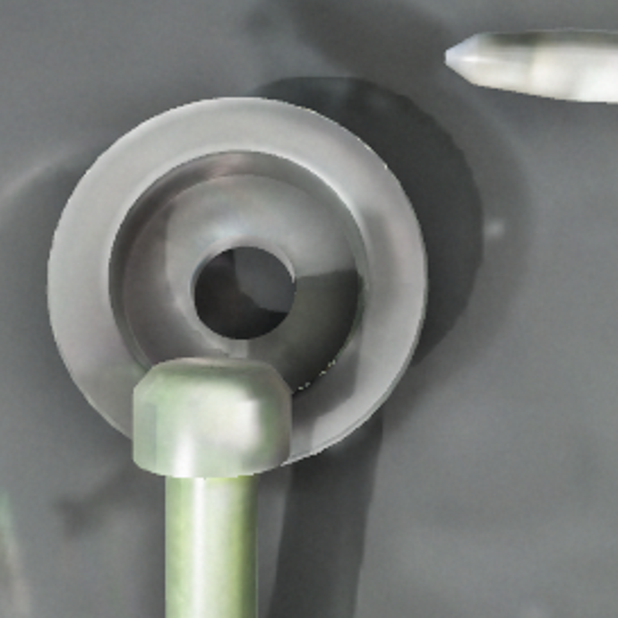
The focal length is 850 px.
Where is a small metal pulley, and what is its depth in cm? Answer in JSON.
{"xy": [322, 213], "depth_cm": 13.0}
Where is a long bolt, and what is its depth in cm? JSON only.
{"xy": [213, 526], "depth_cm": 9.8}
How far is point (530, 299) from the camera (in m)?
0.138
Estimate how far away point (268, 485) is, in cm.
13.0
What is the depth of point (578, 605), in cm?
12.9
